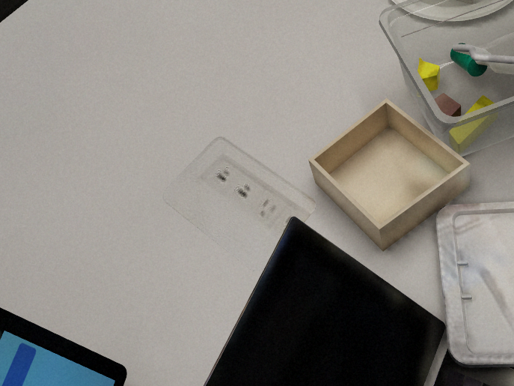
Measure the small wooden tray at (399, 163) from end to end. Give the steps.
Physical span ≈ 14.4 cm
Opposite edges: (353, 123), (427, 218)
Span in the image = √((427 − 353)² + (218 − 123)²) = 120 px
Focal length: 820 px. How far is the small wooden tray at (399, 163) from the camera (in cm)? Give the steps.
Depth = focal length × physical span / span in the image = 820 × 14.4 / 120 = 98.4 cm
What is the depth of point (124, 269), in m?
1.02
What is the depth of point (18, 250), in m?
1.06
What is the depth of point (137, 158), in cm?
111.6
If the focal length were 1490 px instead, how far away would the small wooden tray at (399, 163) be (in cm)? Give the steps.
Depth = focal length × physical span / span in the image = 1490 × 14.4 / 120 = 178.8 cm
